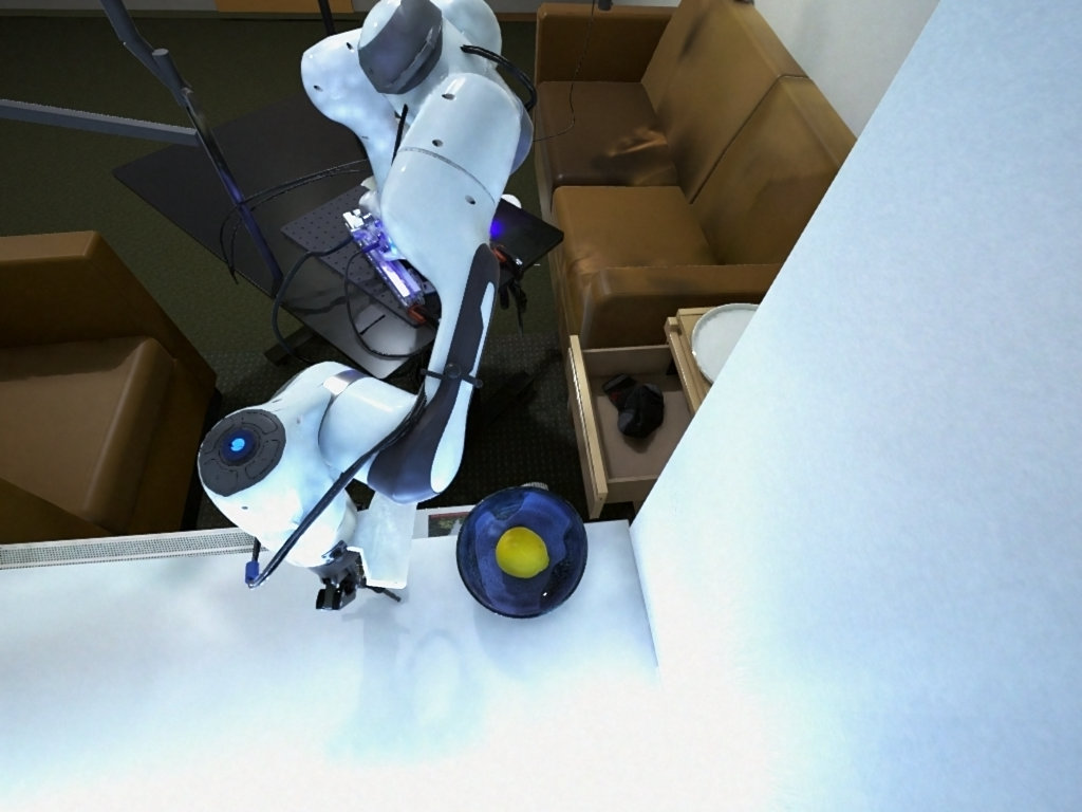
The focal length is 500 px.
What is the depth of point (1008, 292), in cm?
18.7
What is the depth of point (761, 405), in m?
0.365
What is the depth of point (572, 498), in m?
1.610
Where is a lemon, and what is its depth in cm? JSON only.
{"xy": [514, 555], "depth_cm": 67.8}
